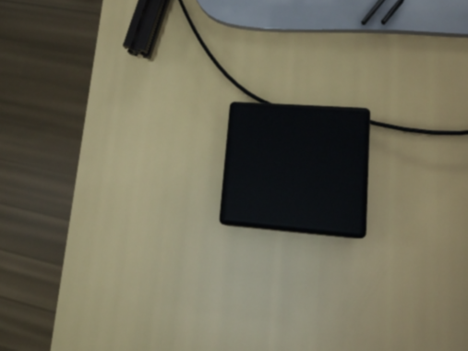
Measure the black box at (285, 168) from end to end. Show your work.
Actual size ≈ 12.4 cm
Edge pixels: (224, 166), (368, 173)
Size in the image = √((368 − 224)² + (173 − 166)²) = 144 px
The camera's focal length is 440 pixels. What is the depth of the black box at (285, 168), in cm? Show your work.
Depth = focal length × actual size ÷ size in the image = 440 × 12.4 ÷ 144 = 37.9 cm
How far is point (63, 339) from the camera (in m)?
0.45
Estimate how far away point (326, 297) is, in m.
0.42
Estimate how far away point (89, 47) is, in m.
1.35
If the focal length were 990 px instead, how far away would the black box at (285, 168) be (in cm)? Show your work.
Depth = focal length × actual size ÷ size in the image = 990 × 12.4 ÷ 144 = 85.2 cm
